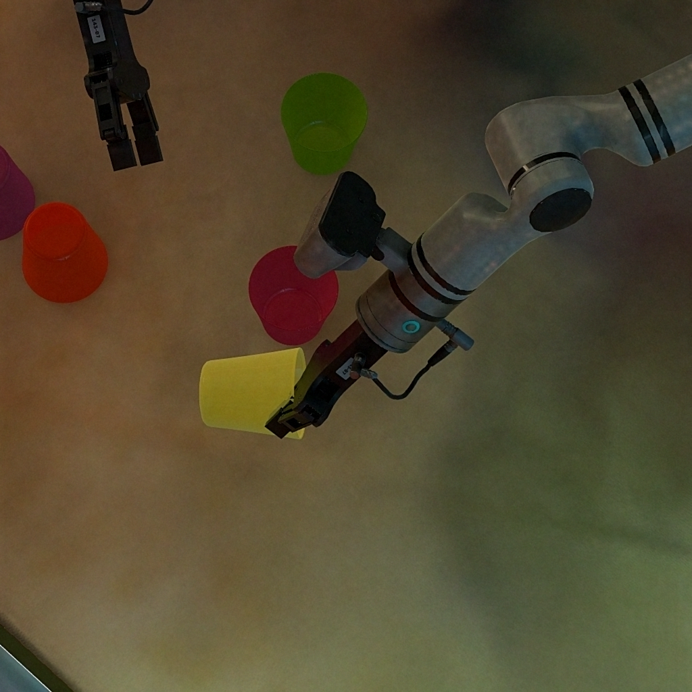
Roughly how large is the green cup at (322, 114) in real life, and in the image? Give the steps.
Physical span: about 9.1 cm
Edge pixels: (298, 164), (342, 76)
Apparent span = sqrt((342 - 298)^2 + (164 - 76)^2) = 98 px
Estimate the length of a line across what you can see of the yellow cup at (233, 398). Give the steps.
Physical span: about 8.1 cm
Edge pixels: (199, 404), (293, 390)
Apparent span = sqrt((293 - 199)^2 + (404 - 390)^2) = 95 px
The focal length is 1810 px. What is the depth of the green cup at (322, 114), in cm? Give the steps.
Distance = focal length * physical span / apparent span = 1810 * 9.1 / 98 = 168.1 cm
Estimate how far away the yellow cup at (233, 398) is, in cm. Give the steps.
Distance = focal length * physical span / apparent span = 1810 * 8.1 / 95 = 154.3 cm
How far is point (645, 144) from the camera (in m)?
1.26
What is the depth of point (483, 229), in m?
1.30
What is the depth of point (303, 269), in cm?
131.3
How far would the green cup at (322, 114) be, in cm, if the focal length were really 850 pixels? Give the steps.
Distance = focal length * physical span / apparent span = 850 * 9.1 / 98 = 78.9 cm
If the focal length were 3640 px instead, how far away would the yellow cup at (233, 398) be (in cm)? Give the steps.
Distance = focal length * physical span / apparent span = 3640 * 8.1 / 95 = 310.4 cm
